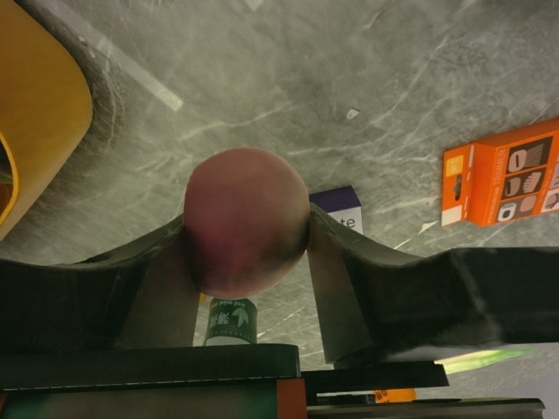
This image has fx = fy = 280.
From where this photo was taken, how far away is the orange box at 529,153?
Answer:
26.1 cm
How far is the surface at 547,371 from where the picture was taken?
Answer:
59.7 cm
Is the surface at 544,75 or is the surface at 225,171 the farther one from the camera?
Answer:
The surface at 544,75
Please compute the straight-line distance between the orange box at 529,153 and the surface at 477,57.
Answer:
10.6 cm
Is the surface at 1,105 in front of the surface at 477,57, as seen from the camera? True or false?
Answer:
True
